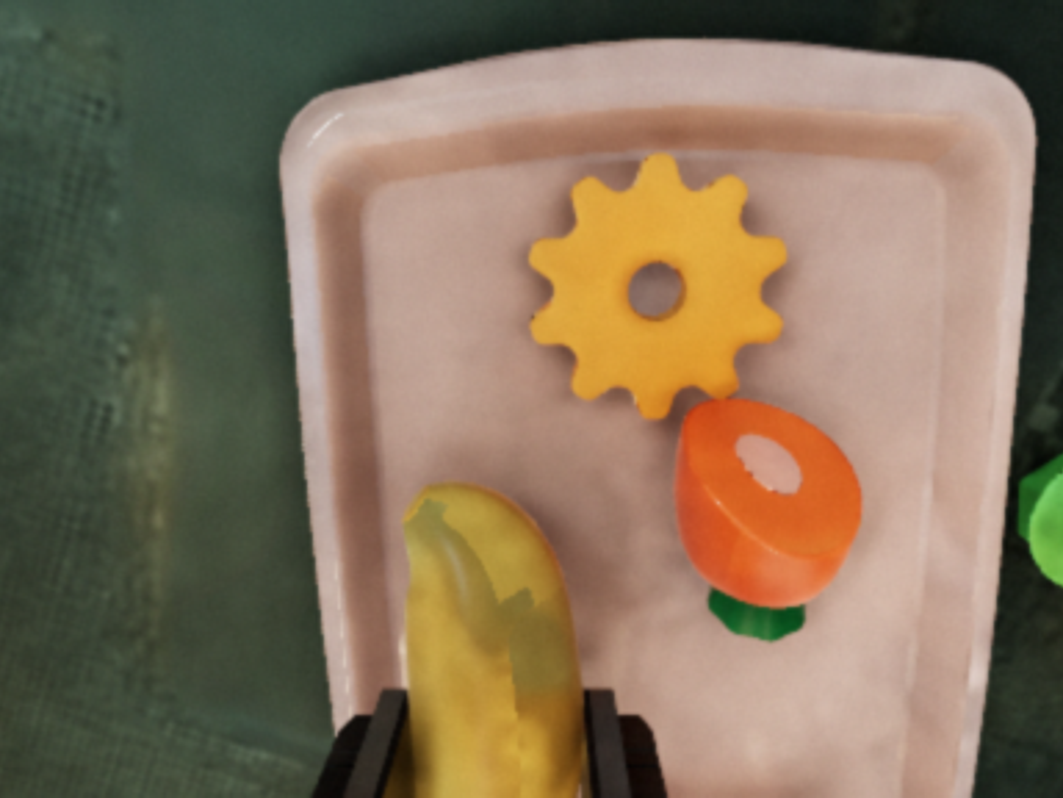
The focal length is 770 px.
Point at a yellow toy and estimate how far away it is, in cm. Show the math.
Location: (505, 652)
Edges: (404, 641), (575, 637)
Span in the image = √((575 - 404)² + (641 - 637)²) = 171 px
Actual span ≈ 3.2 cm
Distance from the camera = focal length × actual span / span in the image = 770 × 3.2 / 171 = 14.4 cm
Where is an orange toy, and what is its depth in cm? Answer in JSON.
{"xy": [795, 519], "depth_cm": 14.3}
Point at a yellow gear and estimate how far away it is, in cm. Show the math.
Location: (627, 223)
Edges: (657, 153), (657, 418)
Span in the image = 418 - 153 = 265 px
Actual span ≈ 5.4 cm
Distance from the camera = focal length × actual span / span in the image = 770 × 5.4 / 265 = 15.7 cm
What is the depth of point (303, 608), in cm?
19.1
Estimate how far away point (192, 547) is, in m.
0.187
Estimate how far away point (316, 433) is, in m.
0.165
